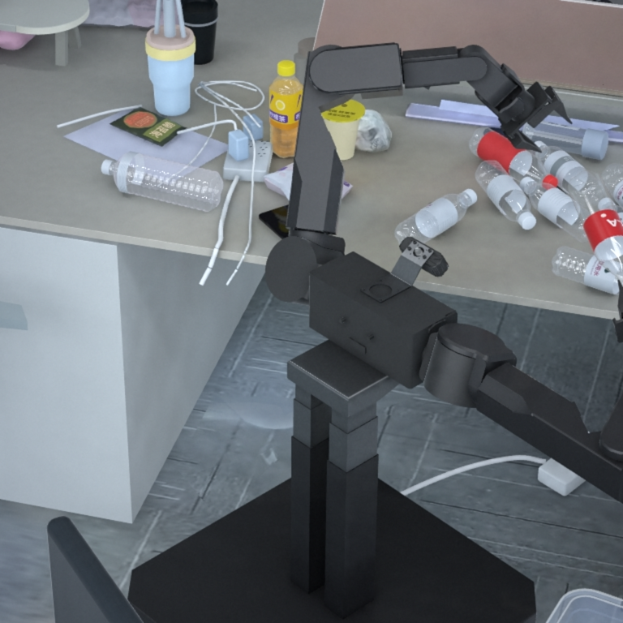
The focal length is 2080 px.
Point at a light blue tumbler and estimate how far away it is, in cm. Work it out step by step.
Position in the image: (168, 66)
Edge pixels: (147, 58), (193, 58)
Span in the image = 193 - 147 = 46 px
Actual span ≈ 9.7 cm
Depth = focal length · actual span / span in the image = 2080 · 9.7 / 46 = 438.6 cm
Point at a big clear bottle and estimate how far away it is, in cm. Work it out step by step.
Position in the image: (161, 182)
Edge pixels: (109, 167), (220, 194)
Span in the image = √((220 - 109)² + (194 - 167)²) = 114 px
Actual span ≈ 23.3 cm
Depth = focal length · actual span / span in the image = 2080 · 23.3 / 114 = 425.1 cm
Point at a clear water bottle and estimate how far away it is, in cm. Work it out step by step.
Position in the image: (438, 216)
Edge pixels: (425, 206), (441, 232)
Span in the image = √((441 - 425)² + (232 - 206)²) = 31 px
Actual span ≈ 5.8 cm
Depth = focal length · actual span / span in the image = 2080 · 5.8 / 31 = 389.2 cm
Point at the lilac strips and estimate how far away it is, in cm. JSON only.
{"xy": [449, 114], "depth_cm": 440.3}
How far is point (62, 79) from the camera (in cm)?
455.4
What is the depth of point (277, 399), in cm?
483.9
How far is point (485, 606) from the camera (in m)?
3.911
